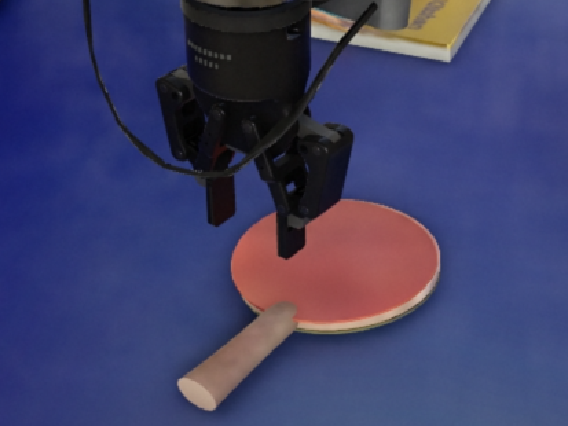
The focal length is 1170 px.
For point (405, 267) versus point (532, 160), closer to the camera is point (405, 267).
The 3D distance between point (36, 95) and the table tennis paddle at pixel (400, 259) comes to 439 millimeters.
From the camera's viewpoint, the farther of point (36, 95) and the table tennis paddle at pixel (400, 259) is point (36, 95).
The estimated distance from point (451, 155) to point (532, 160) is 70 millimeters.
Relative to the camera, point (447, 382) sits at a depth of 777 millimeters.
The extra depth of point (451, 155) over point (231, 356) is 234 millimeters.
